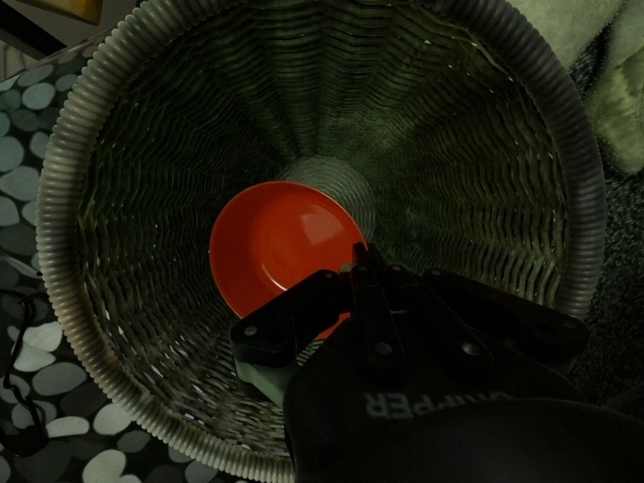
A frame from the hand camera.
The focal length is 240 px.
1. Determine whether pixel 626,63 is positioned at a distance of less than 200 mm from the camera. (yes/no)
No.
2. how far is pixel 492,178 from the wicker basket at 272,83 in real life
156 mm.
3. Which is nearer to the camera, would you say: the black hanger at 33,445 or the wicker basket at 272,83?
The wicker basket.
4. What distance is pixel 333,103 from the camera at?
188 mm.
